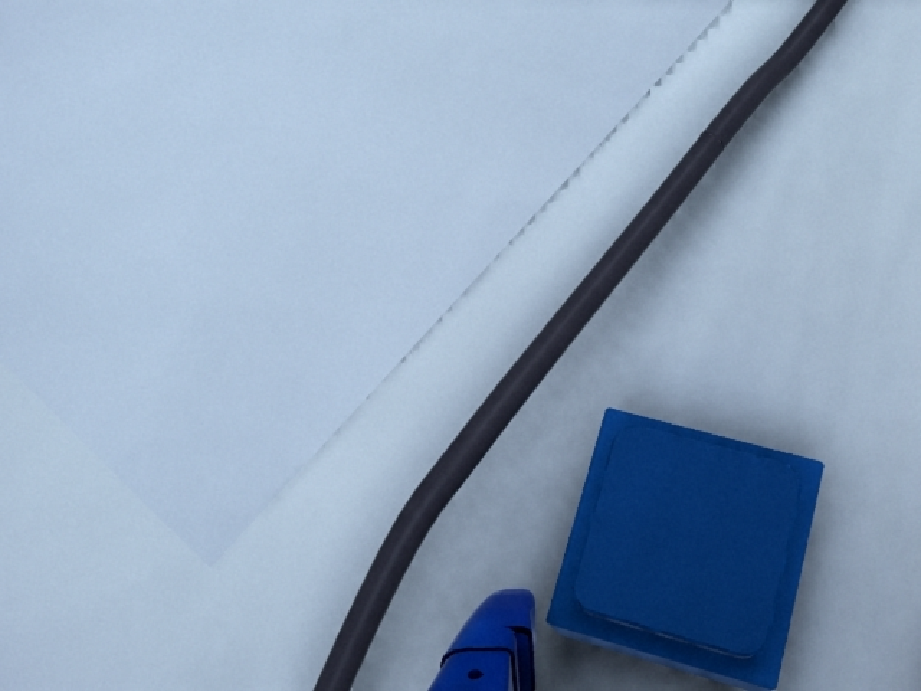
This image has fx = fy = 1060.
the black cable forward separation from the gripper tips along the gripper's axis: 0.9 cm
left or right from the jaws to the black cable: left
fingertips → point (570,16): 11.4 cm
